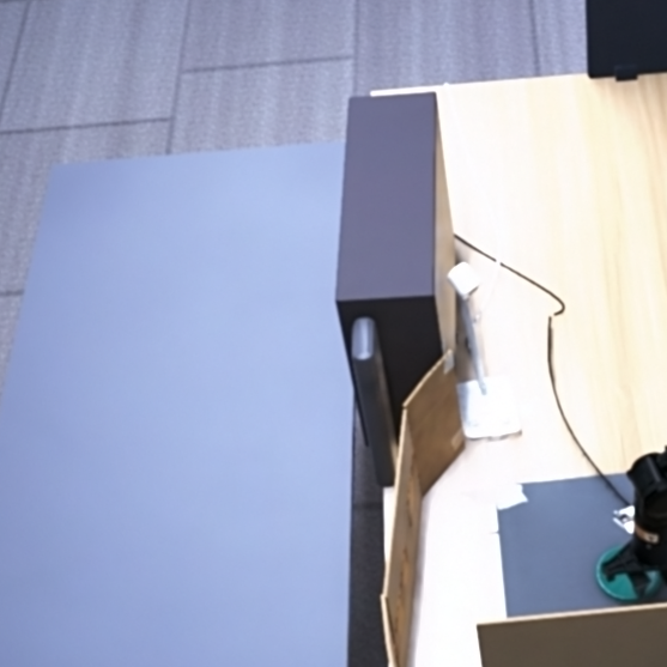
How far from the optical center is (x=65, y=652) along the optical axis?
7.457ft

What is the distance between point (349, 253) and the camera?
224.6cm

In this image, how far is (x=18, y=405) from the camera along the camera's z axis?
101.87 inches

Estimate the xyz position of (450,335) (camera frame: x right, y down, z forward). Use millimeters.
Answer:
(178, 4, 2444)

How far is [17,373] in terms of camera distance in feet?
8.642

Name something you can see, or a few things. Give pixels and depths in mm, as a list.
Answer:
- low cardboard wall (441, 444): 2335 mm

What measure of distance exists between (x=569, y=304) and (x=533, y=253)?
13.1cm

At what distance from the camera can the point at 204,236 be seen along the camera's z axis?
2.786 m

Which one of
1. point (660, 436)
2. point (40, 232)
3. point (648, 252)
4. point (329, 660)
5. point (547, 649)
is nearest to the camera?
point (547, 649)

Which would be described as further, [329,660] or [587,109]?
[587,109]

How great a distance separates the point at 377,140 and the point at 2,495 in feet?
2.566

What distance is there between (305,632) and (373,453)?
0.270 metres

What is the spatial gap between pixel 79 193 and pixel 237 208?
30.2 centimetres

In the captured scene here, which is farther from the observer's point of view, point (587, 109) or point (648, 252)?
point (587, 109)

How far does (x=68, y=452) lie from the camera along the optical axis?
2.510 m

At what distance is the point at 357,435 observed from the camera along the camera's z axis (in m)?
3.408

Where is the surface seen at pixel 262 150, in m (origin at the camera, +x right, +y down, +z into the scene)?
(-0.128, -0.332, 2.914)

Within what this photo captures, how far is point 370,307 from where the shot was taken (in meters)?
2.196
